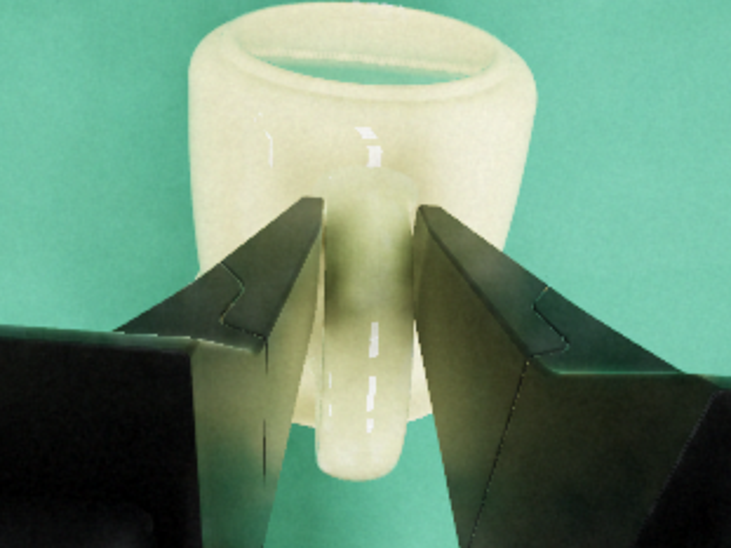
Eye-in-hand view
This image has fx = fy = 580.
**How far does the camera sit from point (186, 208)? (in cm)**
Roughly 23.5 cm

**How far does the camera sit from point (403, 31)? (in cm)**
Roughly 15.1 cm

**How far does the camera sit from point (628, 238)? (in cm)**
Roughly 25.4 cm

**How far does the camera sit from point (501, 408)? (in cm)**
Roughly 6.9 cm

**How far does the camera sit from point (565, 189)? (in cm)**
Roughly 24.3 cm

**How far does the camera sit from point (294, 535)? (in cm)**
Roughly 31.3 cm

